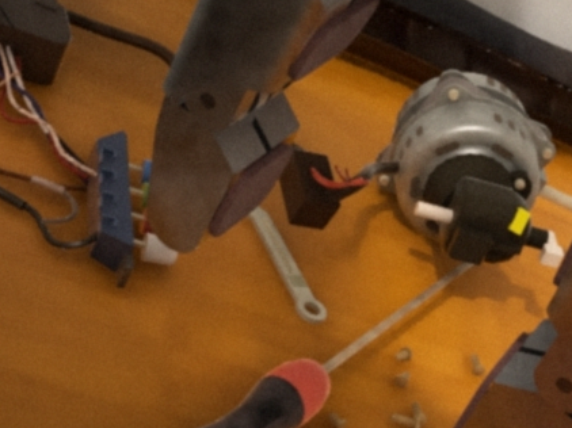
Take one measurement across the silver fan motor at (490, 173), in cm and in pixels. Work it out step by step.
True span ≈ 9.2 cm
Endpoints: (428, 236), (540, 124)
Span in the image = √((540 - 428)² + (236 - 124)²) = 158 px
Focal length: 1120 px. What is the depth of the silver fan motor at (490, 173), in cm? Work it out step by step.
Depth = focal length × true span / span in the image = 1120 × 9.2 / 158 = 65.2 cm
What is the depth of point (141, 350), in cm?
46.5
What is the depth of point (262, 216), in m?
0.576
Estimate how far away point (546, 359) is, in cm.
28.4
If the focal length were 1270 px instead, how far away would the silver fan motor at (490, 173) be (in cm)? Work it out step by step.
Depth = focal length × true span / span in the image = 1270 × 9.2 / 158 = 73.9 cm
